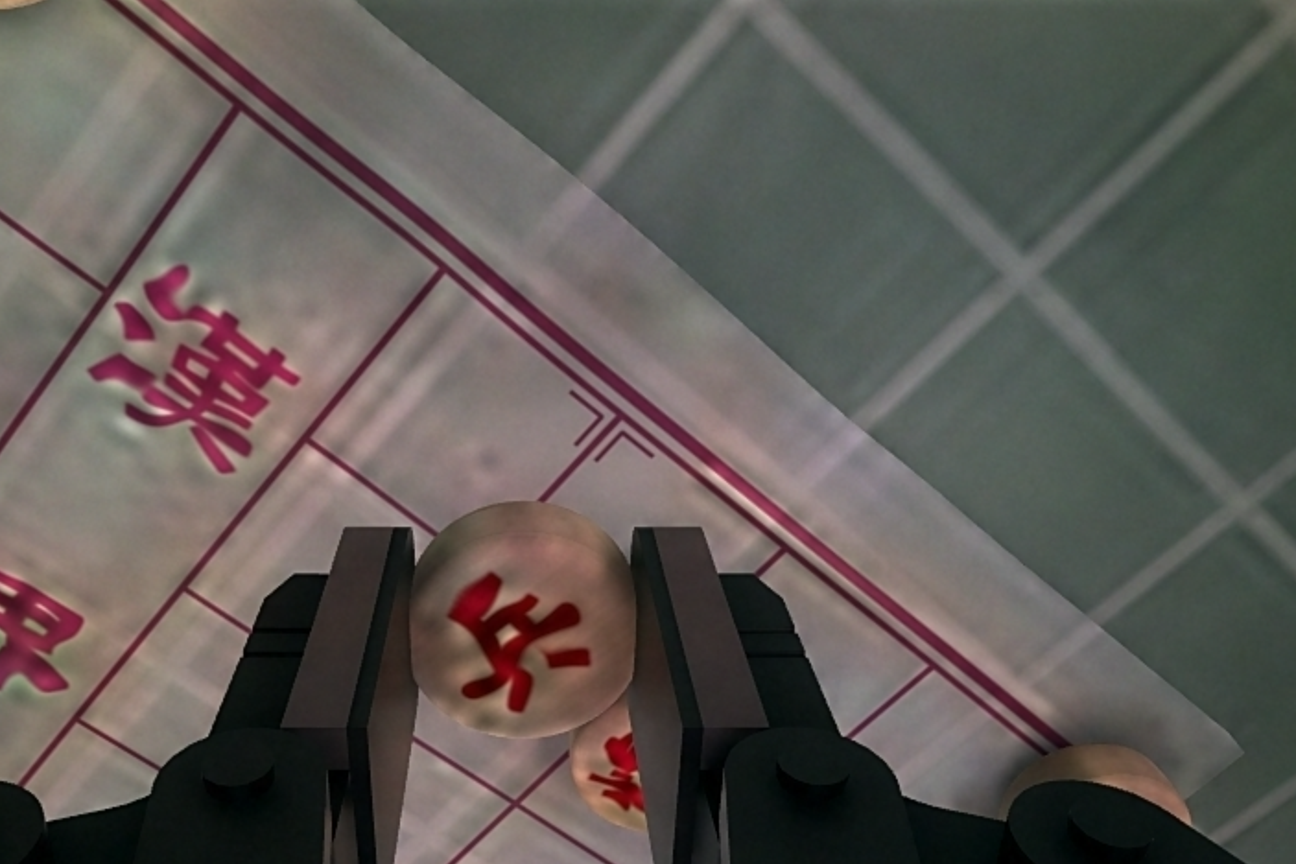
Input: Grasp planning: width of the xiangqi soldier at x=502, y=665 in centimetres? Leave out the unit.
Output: 2.3
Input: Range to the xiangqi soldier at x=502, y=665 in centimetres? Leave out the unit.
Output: 12.1
